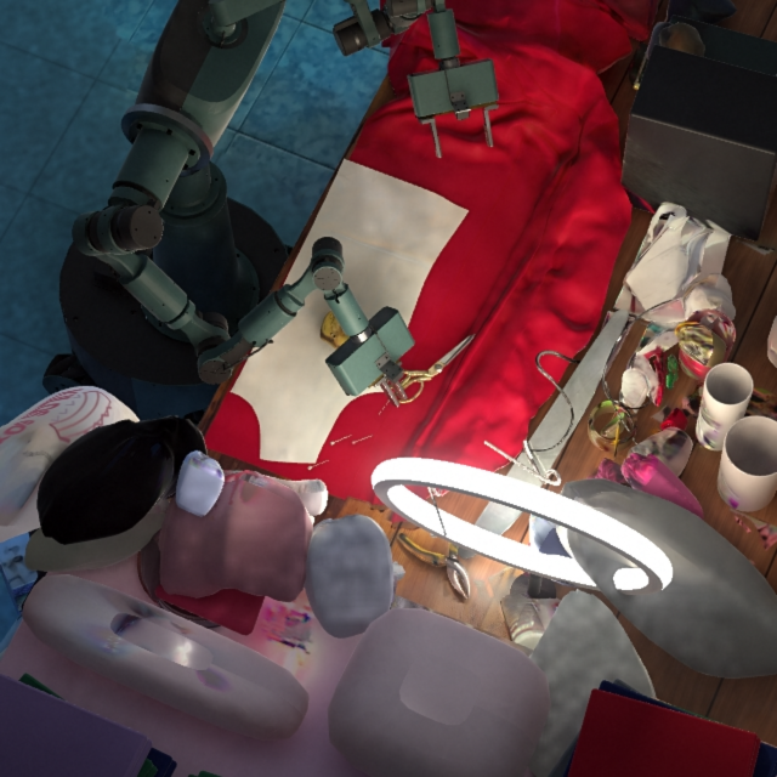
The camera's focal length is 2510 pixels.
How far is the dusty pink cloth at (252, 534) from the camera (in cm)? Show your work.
True size ~ 24.8 cm
Edges: (160, 531), (310, 537)
Size in the image = sqrt((310 - 160)**2 + (537 - 531)**2) = 150 px
Distance from the camera = focal length * true size / size in the image = 2510 * 24.8 / 150 = 415.0 cm
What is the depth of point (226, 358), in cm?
439.4
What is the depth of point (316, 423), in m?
4.463
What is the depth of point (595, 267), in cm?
455.8
